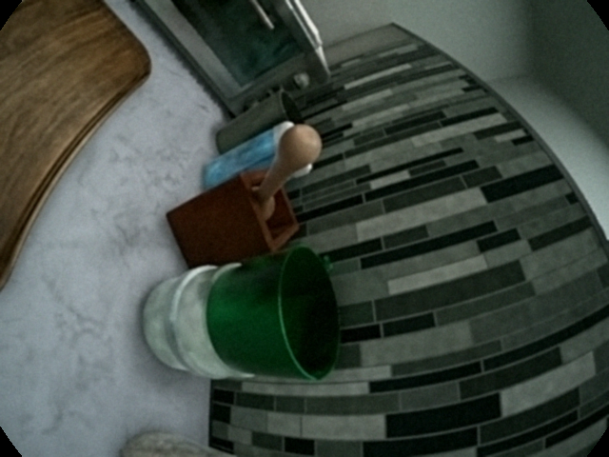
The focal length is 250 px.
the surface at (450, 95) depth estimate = 31 centimeters
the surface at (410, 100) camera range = 35 centimeters
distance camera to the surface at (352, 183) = 32 centimeters
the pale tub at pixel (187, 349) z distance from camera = 17 centimeters
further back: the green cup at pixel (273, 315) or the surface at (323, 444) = the surface at (323, 444)
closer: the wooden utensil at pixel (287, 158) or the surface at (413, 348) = the wooden utensil at pixel (287, 158)
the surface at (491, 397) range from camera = 13 centimeters
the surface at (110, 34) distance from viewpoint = 20 centimeters
